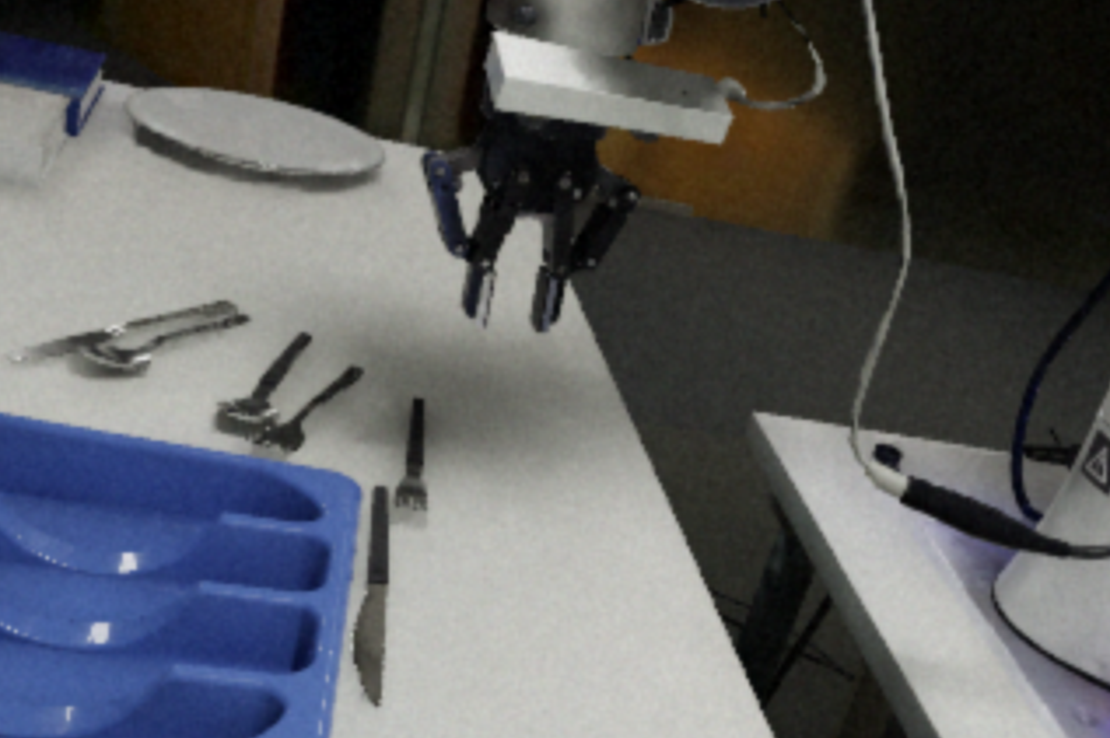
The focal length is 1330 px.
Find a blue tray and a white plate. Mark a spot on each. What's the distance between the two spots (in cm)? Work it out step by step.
Blue tray: pixel (36, 603), depth ≈ 66.8 cm
White plate: pixel (309, 134), depth ≈ 154.2 cm
Offset across the image ≈ 47.4 cm
Depth offset = 154.2 - 66.8 = 87.4 cm
Straight-line distance = √(offset across the image² + depth offset²) = √(47.4² + 87.4²) = 99.4 cm
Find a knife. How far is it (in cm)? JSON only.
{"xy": [372, 669], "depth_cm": 69.2}
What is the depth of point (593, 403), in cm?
109.2
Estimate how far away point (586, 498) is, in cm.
93.9
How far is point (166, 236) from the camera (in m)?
1.164
